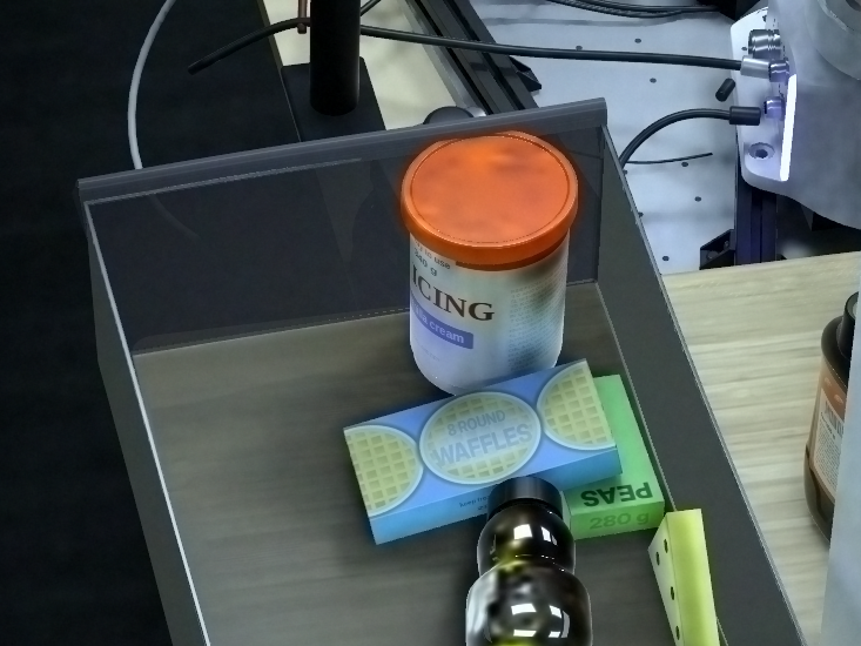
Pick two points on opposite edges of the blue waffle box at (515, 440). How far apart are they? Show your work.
True span ≈ 13.2 cm
Endpoints: (359, 486), (605, 415)
Span in the image = √((605 − 359)² + (486 − 415)²) = 256 px
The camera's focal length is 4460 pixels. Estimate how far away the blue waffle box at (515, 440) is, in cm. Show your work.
Distance = focal length × true span / span in the image = 4460 × 13.2 / 256 = 230.0 cm
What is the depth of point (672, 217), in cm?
282.2
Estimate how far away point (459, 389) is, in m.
2.372
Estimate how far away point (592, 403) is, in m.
2.316
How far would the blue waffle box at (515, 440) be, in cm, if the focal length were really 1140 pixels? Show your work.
Distance = focal length × true span / span in the image = 1140 × 13.2 / 256 = 58.8 cm
